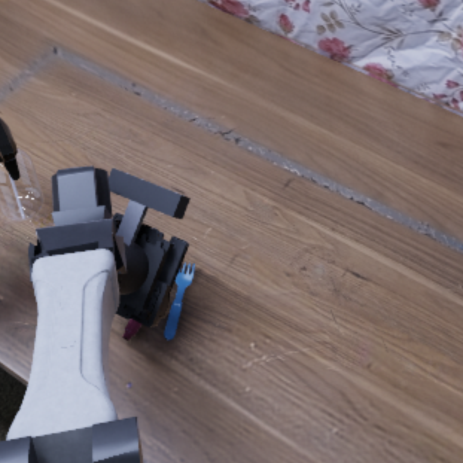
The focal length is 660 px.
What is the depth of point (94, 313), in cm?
48.0
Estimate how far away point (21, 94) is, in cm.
110.1
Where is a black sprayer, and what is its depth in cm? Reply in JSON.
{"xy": [8, 151], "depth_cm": 78.9}
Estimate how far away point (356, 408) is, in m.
0.791
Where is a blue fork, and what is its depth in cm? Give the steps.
Location: (182, 280)
Endpoints: (165, 338), (188, 265)
Size in pixels = sqrt((188 - 165)^2 + (338 - 265)^2) = 77 px
Physical size: about 10.4 cm
Distance = focal length * physical size / size in pixels = 660 * 10.4 / 77 = 89.1 cm
